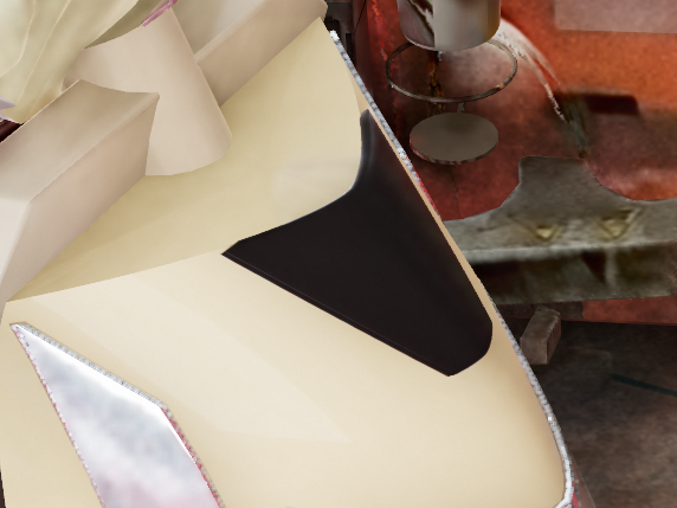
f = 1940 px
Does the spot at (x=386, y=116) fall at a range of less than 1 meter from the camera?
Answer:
nope
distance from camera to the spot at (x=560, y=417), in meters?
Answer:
approx. 2.24 meters
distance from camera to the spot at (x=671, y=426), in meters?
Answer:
approx. 2.22 meters
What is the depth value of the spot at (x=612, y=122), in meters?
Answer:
approx. 2.10 meters
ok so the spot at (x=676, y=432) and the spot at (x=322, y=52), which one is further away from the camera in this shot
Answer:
the spot at (x=676, y=432)
